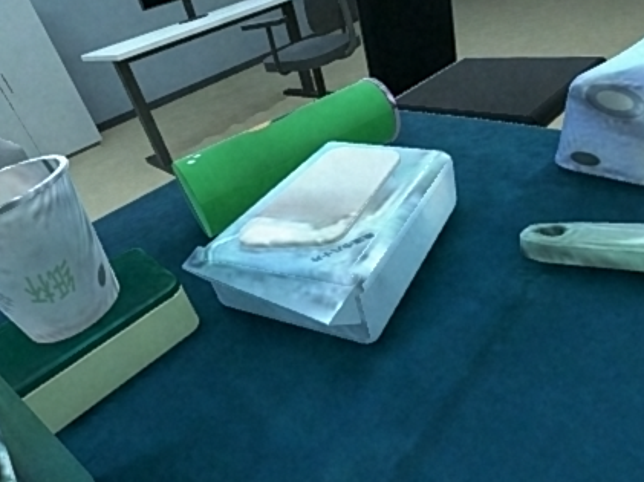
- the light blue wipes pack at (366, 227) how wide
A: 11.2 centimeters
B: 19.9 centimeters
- A
